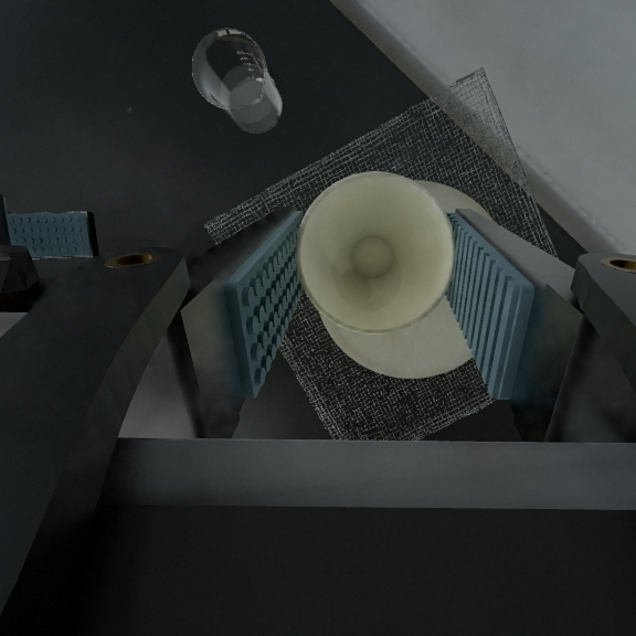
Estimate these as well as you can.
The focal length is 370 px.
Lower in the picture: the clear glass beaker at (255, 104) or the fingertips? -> the fingertips
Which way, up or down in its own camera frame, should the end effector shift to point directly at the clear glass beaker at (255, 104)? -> up
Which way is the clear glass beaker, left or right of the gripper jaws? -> left
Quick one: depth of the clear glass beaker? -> 0.269 m
